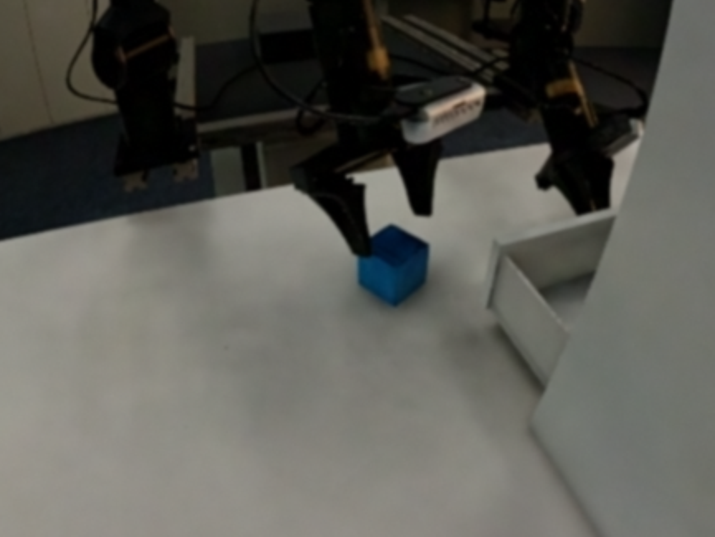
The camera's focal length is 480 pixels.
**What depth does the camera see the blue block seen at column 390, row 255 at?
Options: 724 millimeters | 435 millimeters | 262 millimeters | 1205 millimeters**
435 millimeters

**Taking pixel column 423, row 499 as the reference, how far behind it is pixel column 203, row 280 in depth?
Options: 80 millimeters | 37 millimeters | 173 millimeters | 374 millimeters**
173 millimeters

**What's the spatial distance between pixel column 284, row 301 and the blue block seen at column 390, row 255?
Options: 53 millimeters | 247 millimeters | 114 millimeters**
114 millimeters

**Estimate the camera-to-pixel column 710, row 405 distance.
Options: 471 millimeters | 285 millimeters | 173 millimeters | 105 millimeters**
173 millimeters

